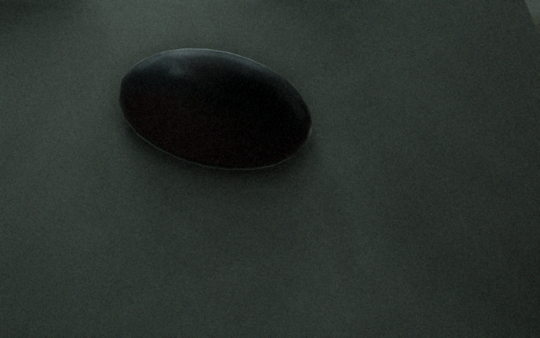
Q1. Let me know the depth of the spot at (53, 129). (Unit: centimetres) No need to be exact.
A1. 36 cm

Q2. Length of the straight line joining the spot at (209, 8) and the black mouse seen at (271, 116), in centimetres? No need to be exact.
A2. 10 cm

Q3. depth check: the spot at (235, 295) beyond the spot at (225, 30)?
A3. nope

